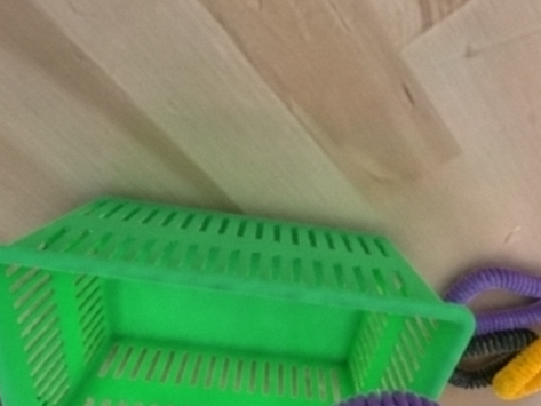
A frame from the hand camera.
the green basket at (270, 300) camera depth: 20.3 cm
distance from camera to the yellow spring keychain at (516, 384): 18.9 cm
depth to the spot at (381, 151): 16.1 cm
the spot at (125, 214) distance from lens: 16.4 cm
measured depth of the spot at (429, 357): 14.4 cm
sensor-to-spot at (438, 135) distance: 15.6 cm
